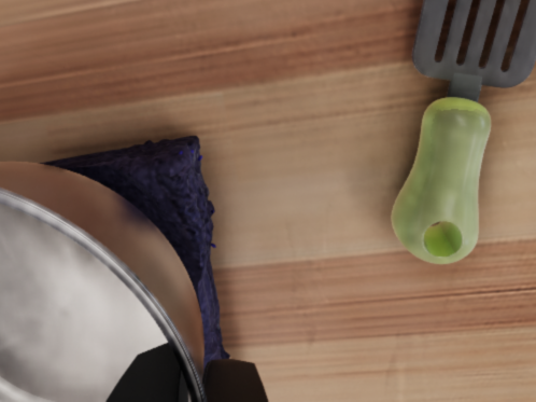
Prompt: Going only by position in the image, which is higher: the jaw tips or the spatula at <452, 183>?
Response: the spatula at <452, 183>

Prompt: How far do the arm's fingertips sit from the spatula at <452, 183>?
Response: 8.5 cm

